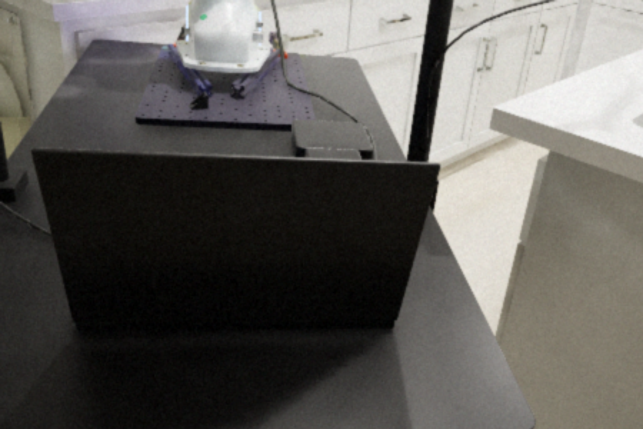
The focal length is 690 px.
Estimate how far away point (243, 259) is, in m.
0.623
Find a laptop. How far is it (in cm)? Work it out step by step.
Pixel: (196, 276)
Endpoints: (53, 239), (415, 252)
Size in pixels = sqrt((415 - 53)^2 + (252 - 239)^2) = 362 px
True size: about 31.7 cm
Depth = focal length * true size / size in pixels = 690 * 31.7 / 362 = 60.4 cm
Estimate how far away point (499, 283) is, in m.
2.413
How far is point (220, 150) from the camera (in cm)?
108.7
